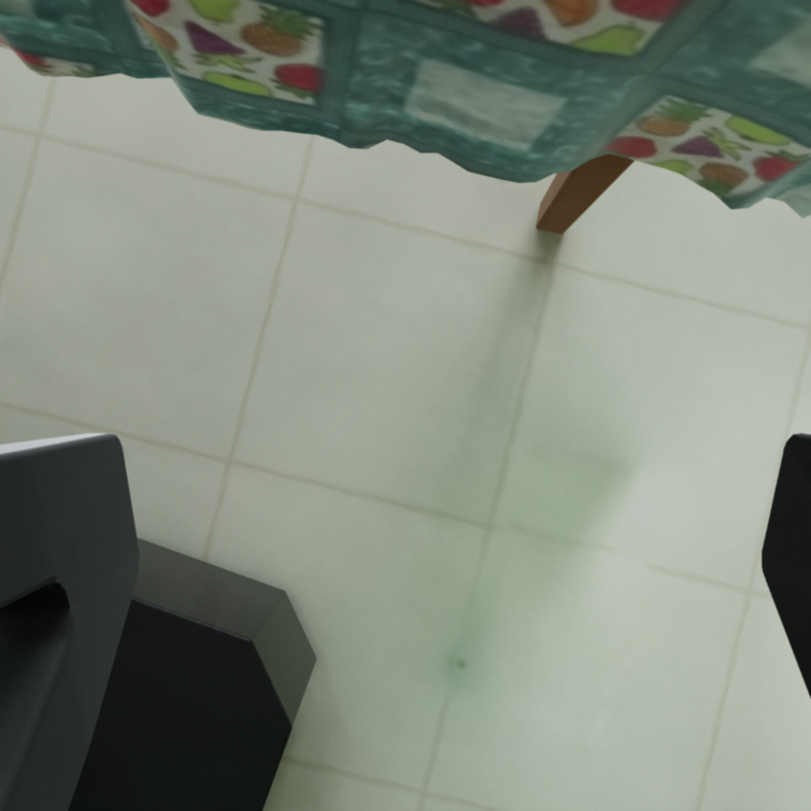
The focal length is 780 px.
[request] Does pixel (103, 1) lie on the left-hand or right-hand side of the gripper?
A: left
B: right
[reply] A
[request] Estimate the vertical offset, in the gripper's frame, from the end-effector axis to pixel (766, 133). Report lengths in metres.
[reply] up: 0.011 m
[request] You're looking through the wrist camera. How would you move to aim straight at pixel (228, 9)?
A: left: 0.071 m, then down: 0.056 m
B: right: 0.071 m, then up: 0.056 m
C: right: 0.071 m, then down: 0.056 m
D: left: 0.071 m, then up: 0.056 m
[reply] D
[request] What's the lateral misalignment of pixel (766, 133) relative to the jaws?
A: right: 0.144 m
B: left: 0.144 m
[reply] A
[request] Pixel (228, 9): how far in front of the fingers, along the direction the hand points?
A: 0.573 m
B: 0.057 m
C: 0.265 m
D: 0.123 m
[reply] C
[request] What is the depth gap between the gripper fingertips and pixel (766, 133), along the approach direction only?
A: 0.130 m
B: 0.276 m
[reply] B
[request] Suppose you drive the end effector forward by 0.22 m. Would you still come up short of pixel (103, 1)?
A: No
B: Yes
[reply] B
